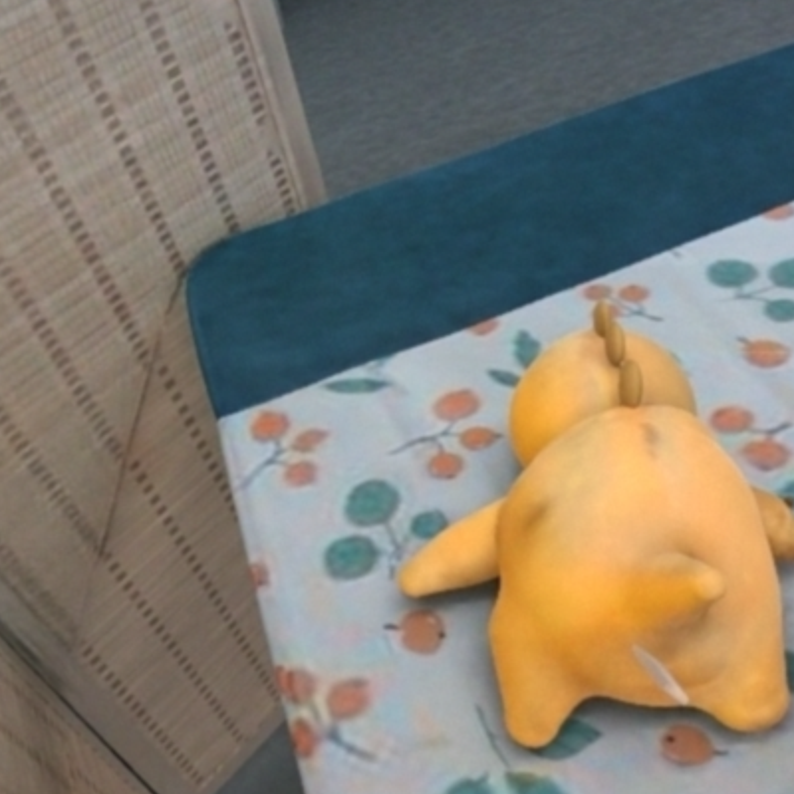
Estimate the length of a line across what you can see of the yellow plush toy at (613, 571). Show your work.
Physical size ~ 16.3 cm
Opposite edges: (518, 459), (750, 730)
Apparent size = sqrt((750 - 518)**2 + (730 - 459)**2) = 357 px
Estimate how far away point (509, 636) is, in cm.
36.4
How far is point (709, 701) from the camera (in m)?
0.345
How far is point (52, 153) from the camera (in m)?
0.618
